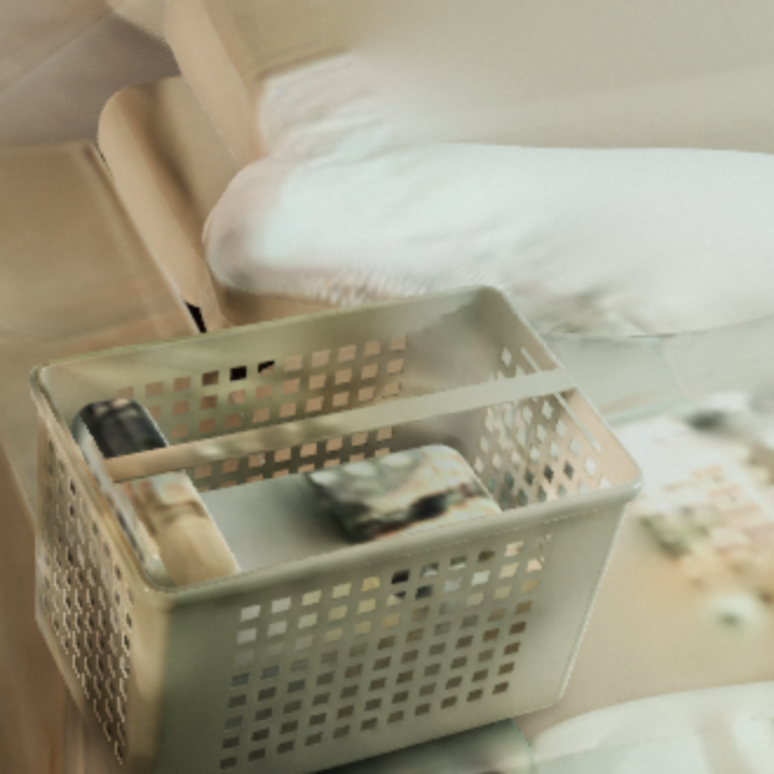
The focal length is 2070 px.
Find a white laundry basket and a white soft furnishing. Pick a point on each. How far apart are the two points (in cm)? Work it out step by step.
White laundry basket: pixel (165, 742), depth ~ 165.0 cm
White soft furnishing: pixel (449, 209), depth ~ 217.6 cm
Difference across the image ~ 56.4 cm
Depth difference = 217.6 - 165.0 = 52.6 cm
Total distance = sqrt(difference across the image**2 + depth difference**2) = sqrt(56.4**2 + 52.6**2) = 77.1 cm
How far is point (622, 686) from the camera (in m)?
1.929
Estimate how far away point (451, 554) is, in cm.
164.8
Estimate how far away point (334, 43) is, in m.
2.265
